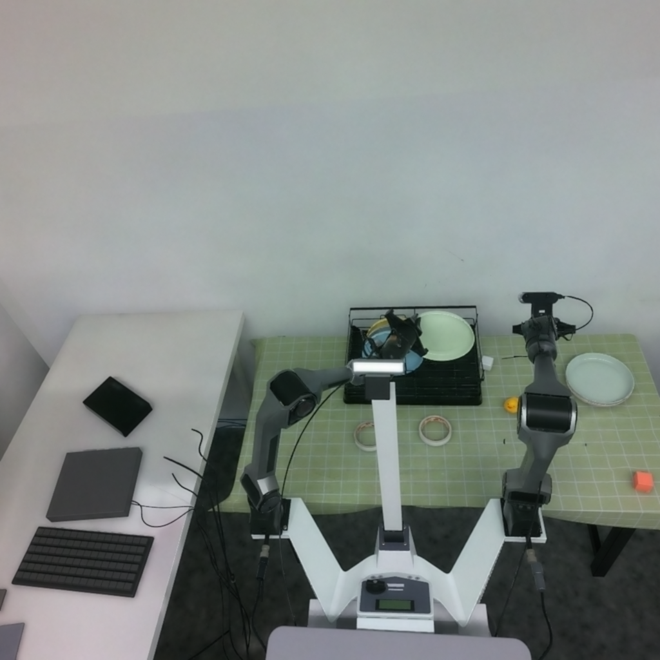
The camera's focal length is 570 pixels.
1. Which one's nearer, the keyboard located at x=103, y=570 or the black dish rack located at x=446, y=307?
The keyboard.
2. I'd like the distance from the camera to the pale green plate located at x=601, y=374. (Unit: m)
~1.70 m.
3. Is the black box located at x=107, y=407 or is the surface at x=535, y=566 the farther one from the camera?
The black box located at x=107, y=407.
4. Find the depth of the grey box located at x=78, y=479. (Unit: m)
~1.54 m.
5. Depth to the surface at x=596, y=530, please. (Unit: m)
~1.97 m.
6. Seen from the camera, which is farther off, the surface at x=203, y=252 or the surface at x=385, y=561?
The surface at x=203, y=252.
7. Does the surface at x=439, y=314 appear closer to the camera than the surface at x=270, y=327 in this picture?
Yes.
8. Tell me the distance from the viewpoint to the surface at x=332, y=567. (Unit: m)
~1.38 m.
